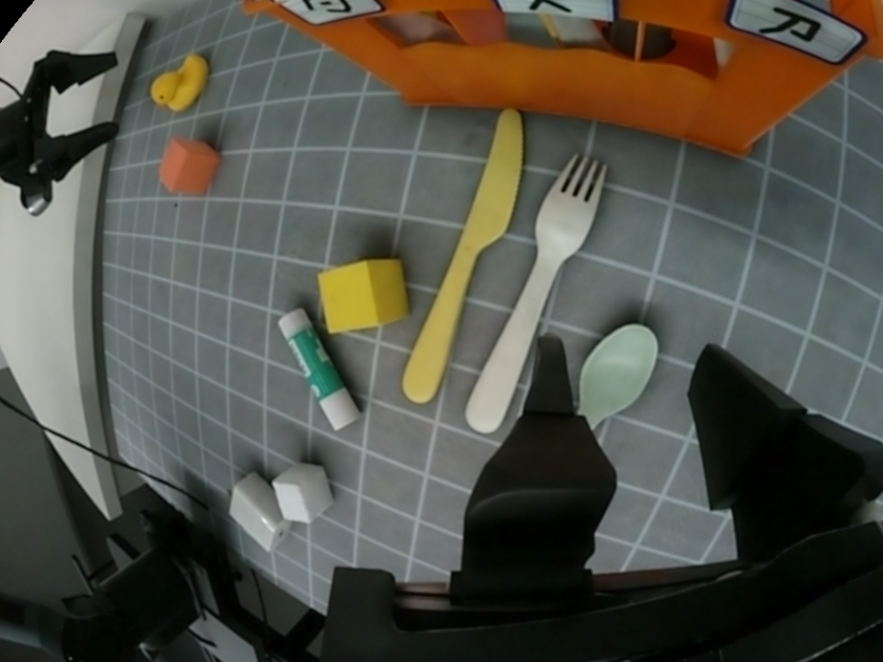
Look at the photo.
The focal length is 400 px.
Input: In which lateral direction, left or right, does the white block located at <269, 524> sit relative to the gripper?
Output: left
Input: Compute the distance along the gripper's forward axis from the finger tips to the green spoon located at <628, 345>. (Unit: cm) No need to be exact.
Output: 6
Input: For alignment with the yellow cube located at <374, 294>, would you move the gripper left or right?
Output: left
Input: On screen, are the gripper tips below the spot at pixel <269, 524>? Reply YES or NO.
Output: NO
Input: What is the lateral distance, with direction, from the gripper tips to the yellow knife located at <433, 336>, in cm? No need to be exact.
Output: left: 7
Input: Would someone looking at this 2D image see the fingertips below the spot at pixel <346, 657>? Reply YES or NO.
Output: NO
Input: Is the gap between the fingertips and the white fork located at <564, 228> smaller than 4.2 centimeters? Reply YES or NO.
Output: NO
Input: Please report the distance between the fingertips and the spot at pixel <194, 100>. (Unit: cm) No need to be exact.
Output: 41
